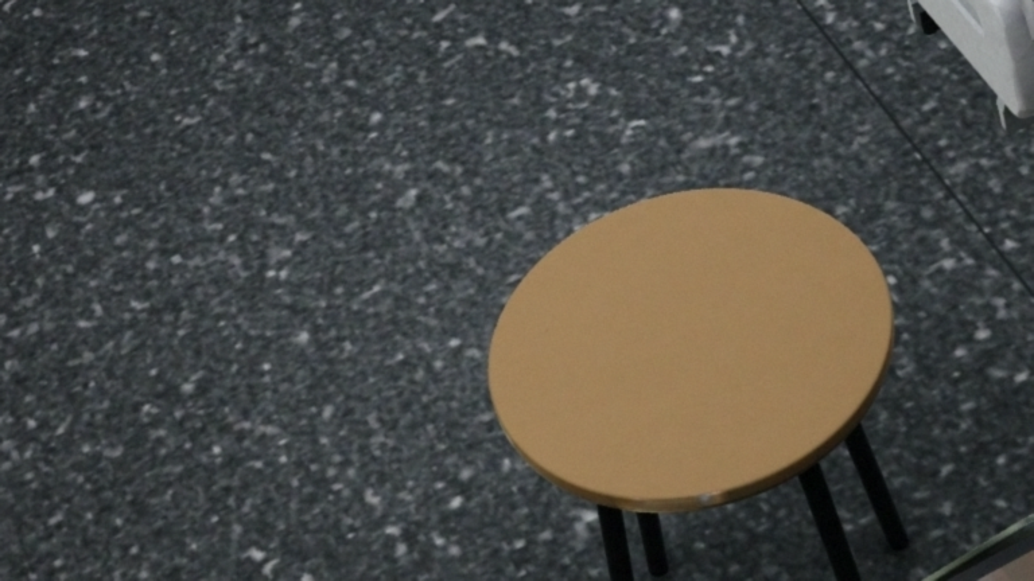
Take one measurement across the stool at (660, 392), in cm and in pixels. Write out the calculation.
Physical size ≈ 31.4 cm
Edge pixels: (492, 403), (884, 378)
Apparent size = √((884 - 492)² + (403 - 378)²) = 393 px
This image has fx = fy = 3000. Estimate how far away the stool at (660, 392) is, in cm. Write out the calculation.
Depth = focal length × physical size / apparent size = 3000 × 31.4 / 393 = 239.7 cm
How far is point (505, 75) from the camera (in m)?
3.333
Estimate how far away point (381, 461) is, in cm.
299.1
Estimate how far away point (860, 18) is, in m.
3.262
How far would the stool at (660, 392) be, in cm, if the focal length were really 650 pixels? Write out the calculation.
Depth = focal length × physical size / apparent size = 650 × 31.4 / 393 = 51.9 cm
